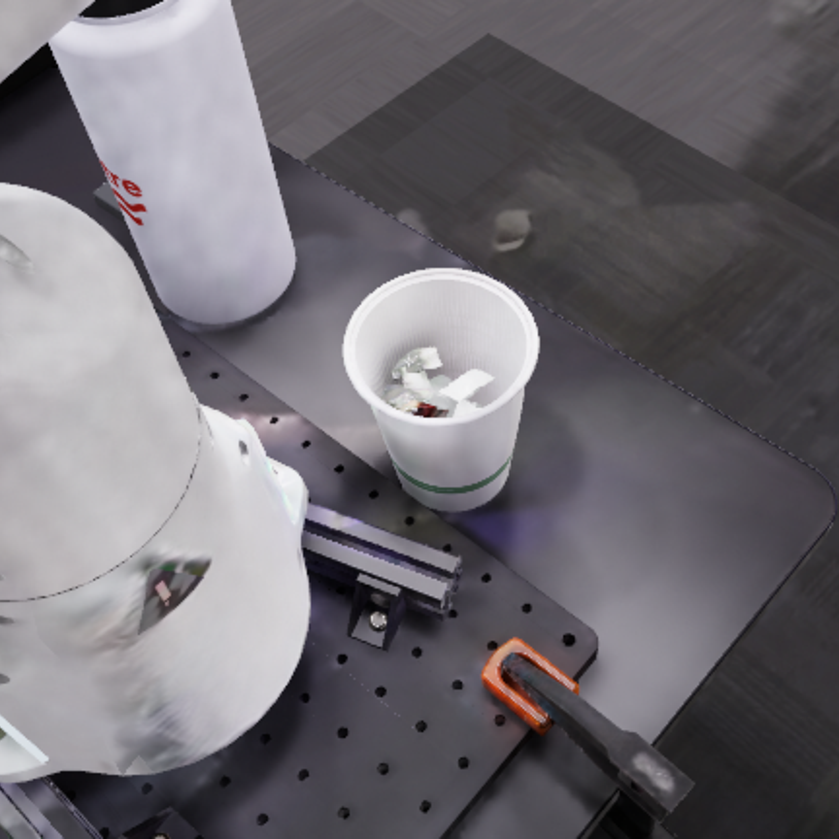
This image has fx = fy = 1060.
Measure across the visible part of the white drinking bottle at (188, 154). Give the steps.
True span ≈ 8.7 cm
Endpoints: (107, 176), (263, 135)
Span in the image = √((263 - 107)² + (176 - 135)²) = 161 px
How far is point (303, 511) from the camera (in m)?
0.504
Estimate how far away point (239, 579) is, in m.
0.413
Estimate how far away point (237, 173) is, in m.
0.567
